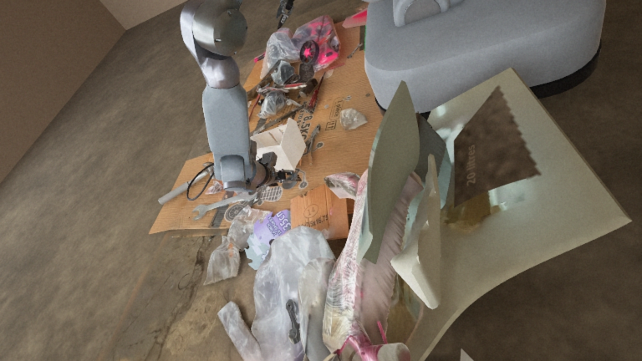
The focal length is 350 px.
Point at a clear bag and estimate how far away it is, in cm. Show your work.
Location: (358, 119)
Edges: (340, 121), (364, 115)
Span in the image = √((364 - 340)² + (121 - 115)²) = 25 px
Real span ≈ 9.3 cm
Distance = focal length · real span / span in the image = 350 · 9.3 / 25 = 130.2 cm
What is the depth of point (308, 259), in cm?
86.9
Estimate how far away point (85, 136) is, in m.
2.329
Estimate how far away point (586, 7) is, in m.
0.785
